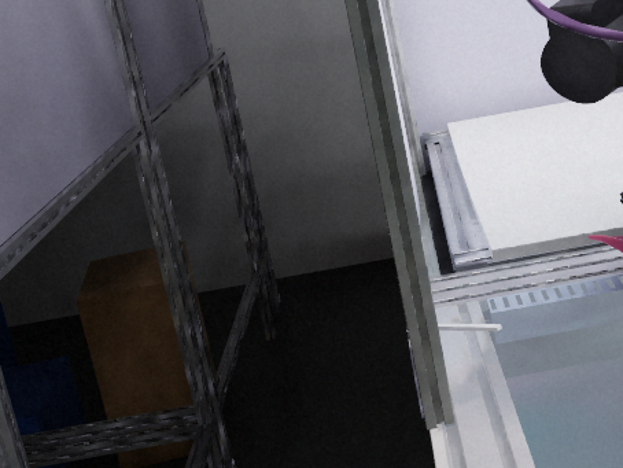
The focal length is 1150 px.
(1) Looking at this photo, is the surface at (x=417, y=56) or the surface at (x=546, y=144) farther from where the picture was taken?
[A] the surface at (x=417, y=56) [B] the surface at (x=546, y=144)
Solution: A
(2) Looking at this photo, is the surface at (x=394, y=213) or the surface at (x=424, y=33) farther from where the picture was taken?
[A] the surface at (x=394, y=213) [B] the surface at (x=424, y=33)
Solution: B
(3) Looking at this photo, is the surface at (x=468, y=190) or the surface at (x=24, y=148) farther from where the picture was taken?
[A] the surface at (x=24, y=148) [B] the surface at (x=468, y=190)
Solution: A
